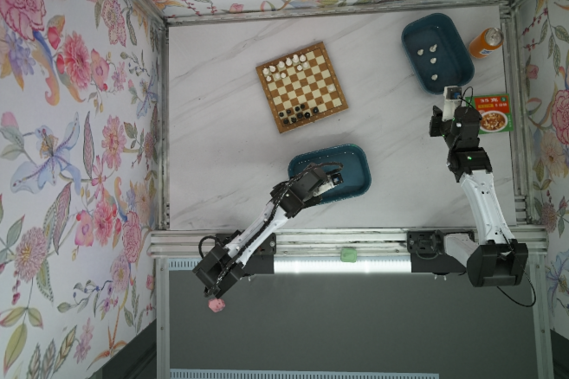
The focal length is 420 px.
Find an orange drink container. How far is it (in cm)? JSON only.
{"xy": [493, 38], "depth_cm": 122.7}
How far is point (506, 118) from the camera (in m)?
1.310
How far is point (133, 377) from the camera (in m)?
1.582
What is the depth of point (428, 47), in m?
1.355
